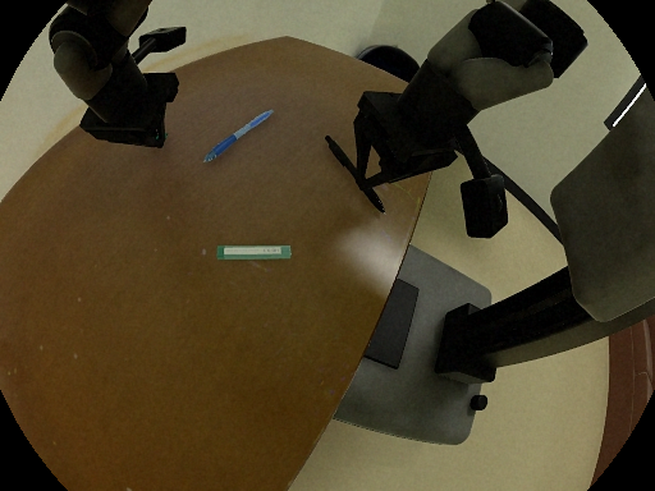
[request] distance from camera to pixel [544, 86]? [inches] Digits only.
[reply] 3.8
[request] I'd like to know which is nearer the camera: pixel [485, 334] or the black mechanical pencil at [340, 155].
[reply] black mechanical pencil at [340, 155]
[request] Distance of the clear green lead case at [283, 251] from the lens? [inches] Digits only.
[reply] 8.4
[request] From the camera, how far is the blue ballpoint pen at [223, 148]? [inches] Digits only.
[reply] 10.1
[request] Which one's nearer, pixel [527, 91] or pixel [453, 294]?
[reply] pixel [527, 91]
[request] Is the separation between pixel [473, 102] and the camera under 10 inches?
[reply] Yes
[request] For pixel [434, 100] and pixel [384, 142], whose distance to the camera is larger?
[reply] pixel [384, 142]
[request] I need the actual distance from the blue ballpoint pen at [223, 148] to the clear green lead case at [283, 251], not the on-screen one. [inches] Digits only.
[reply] 6.0
